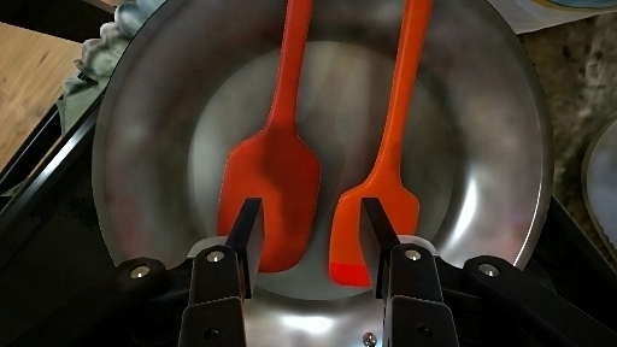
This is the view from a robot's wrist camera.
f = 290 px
- camera range to the red spatula at pixel [280, 159]: 214 mm
- point [442, 205] depth estimate: 255 mm
- 3D distance between the red spatula at pixel [280, 159] and point [188, 63]: 94 mm
- nearer to lens (point [518, 275] / point [163, 163]): point [518, 275]
- viewer distance to point [188, 63]: 208 mm
